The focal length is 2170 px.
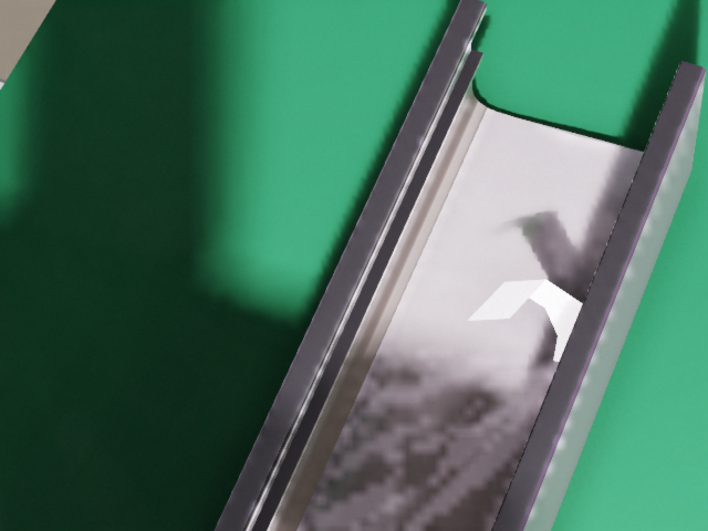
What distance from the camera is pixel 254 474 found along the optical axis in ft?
1.430

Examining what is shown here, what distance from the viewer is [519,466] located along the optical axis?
1.421 ft

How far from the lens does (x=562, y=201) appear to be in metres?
0.512

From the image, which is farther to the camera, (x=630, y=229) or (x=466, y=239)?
(x=466, y=239)

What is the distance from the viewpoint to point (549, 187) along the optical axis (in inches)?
20.25

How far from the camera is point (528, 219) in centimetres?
51.1

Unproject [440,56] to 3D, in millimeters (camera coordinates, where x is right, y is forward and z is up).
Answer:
(19, 480, 46)

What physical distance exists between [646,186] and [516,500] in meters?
0.077

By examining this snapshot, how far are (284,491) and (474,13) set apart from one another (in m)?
0.116

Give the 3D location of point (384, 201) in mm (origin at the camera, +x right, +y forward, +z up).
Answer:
(7, 464, 14)

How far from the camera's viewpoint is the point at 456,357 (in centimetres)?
49.5

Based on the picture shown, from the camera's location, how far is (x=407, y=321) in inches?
19.68

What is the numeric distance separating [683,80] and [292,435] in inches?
4.53

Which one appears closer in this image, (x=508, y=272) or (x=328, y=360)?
(x=328, y=360)

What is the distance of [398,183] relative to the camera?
0.466 meters

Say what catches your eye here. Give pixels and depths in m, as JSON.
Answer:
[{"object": "tape strip", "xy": [500, 304], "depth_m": 0.454}]

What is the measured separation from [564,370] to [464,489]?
0.161 feet

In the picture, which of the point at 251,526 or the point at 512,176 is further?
the point at 512,176
